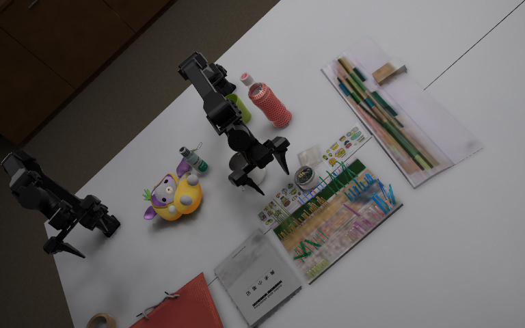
Q1. Would you say the long striped rectangular sheet at (417, 116) is wider than 40 cm? Yes or no?
A1. no

Q2. Edge to edge, how wide is the pink drink bottle at (264, 93) (centimeters)?
A2. 6 cm

Q3. Can you estimate how far the colourful board at (308, 234) is from the grey book at (253, 278) (centimeters)?
A3. 19 cm

